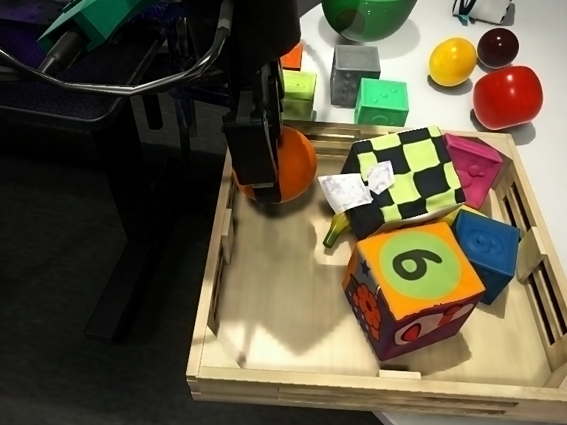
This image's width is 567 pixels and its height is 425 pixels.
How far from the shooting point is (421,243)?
36.4 centimetres

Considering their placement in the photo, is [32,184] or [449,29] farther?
[32,184]

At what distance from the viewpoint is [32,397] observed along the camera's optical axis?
1.063 m

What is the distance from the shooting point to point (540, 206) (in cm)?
51.0

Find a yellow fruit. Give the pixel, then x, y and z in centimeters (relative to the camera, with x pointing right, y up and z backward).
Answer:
(455, 60), at (22.1, 19.5, -59.6)

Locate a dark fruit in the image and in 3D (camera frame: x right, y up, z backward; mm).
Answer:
(495,45), at (290, 228, -636)

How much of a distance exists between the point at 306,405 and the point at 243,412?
770 millimetres

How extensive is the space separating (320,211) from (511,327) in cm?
20.6

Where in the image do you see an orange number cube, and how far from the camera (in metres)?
[403,316], 0.329 metres

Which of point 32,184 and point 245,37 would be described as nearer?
point 245,37

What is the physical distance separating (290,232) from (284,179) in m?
0.103

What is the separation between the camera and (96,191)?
4.777ft

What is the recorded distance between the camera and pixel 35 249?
4.306 ft

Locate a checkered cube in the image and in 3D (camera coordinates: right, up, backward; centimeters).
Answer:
(373, 192), at (7.2, 1.6, -37.2)

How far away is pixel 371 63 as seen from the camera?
577mm

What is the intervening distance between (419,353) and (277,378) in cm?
13.6

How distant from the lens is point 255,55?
294 mm

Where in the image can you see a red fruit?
(496, 97)

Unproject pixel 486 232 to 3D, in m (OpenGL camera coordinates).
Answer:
(0.180, -0.017, -0.414)

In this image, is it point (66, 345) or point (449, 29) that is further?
point (66, 345)

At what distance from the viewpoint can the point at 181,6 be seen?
0.301 meters

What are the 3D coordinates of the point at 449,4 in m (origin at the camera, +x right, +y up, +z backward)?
(0.280, 0.353, -0.787)
